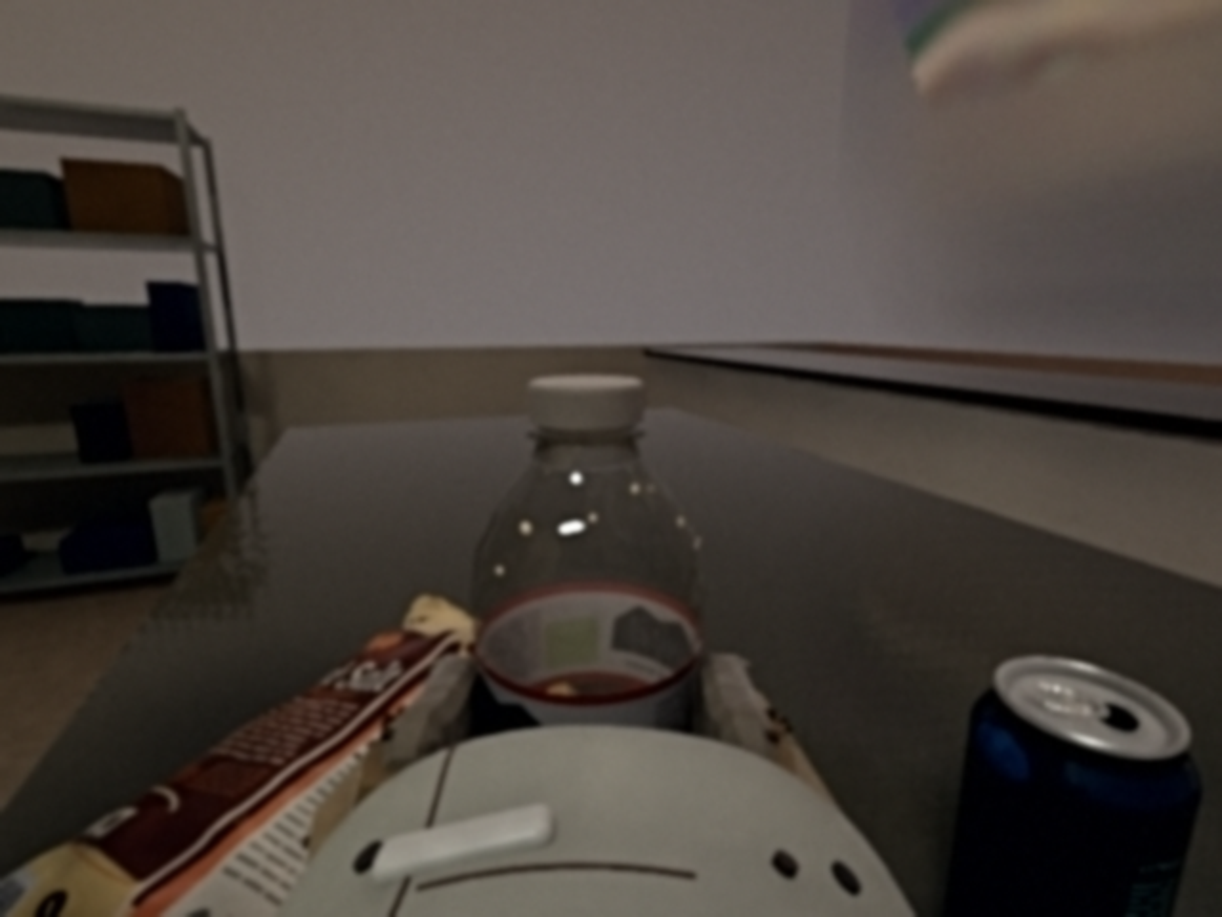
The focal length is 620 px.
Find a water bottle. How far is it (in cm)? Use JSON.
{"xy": [590, 579], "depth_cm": 13.9}
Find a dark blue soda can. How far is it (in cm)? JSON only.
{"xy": [1033, 778], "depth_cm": 20.3}
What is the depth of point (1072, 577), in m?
0.620
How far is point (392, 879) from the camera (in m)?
0.055
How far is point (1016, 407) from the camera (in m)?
1.355
